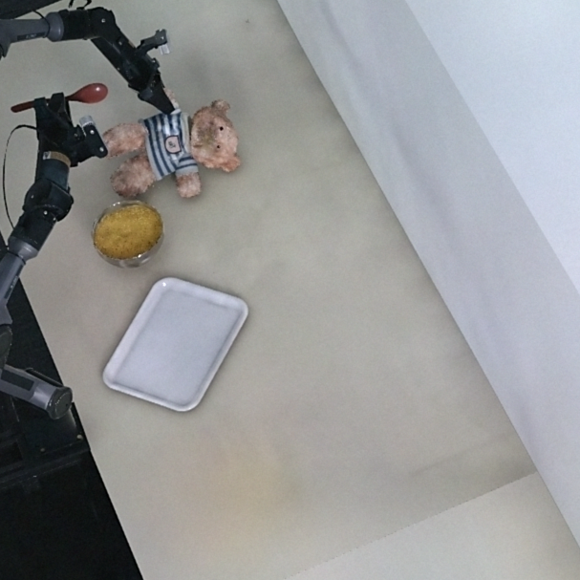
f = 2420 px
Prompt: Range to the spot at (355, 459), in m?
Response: Roughly 4.31 m.

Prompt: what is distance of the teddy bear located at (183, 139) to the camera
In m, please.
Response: Roughly 4.68 m.

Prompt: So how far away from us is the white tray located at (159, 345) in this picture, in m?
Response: Estimated at 4.51 m.

